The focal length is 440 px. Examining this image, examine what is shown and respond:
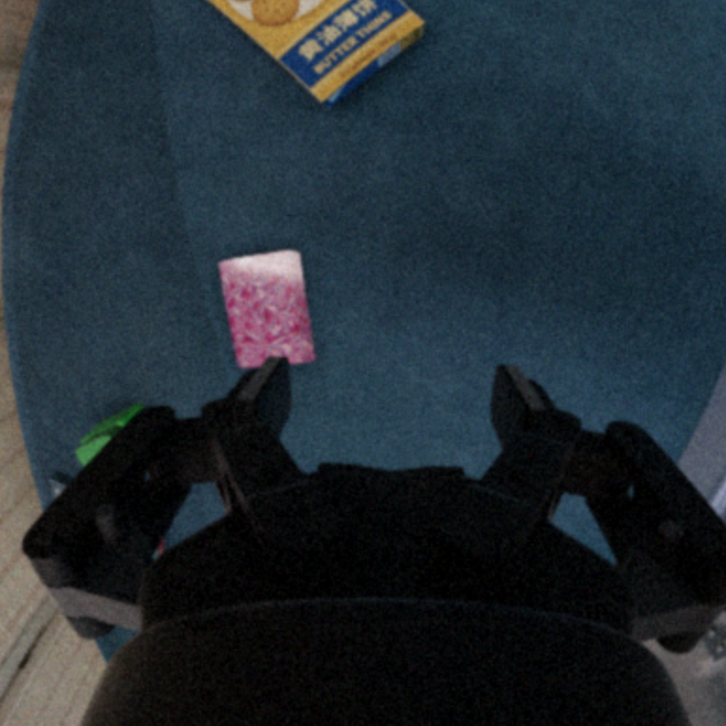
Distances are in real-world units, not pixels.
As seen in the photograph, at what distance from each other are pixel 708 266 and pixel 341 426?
1.139 feet

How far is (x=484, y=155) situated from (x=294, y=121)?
0.136 m

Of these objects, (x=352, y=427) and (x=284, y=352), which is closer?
(x=284, y=352)

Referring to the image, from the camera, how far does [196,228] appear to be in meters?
0.310

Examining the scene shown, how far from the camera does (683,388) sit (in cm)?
32.5

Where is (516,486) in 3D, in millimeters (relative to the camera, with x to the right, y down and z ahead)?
(27, 22, 72)

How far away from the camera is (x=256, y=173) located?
0.293 metres

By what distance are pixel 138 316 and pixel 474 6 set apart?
0.357 m

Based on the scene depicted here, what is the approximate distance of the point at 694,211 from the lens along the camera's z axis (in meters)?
0.269

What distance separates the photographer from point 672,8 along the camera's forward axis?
0.206m

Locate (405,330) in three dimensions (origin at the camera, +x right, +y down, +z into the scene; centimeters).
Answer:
(3.2, -2.5, 32.8)

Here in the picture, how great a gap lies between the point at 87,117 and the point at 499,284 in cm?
36.5

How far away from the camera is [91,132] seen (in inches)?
11.10

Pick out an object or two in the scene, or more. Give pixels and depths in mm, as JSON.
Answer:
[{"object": "pink patterned rectangle", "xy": [247, 301], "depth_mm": 322}]

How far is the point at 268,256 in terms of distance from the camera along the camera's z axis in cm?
30.9

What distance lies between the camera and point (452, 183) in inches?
11.25

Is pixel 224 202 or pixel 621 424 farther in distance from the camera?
pixel 224 202

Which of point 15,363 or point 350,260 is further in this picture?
point 15,363
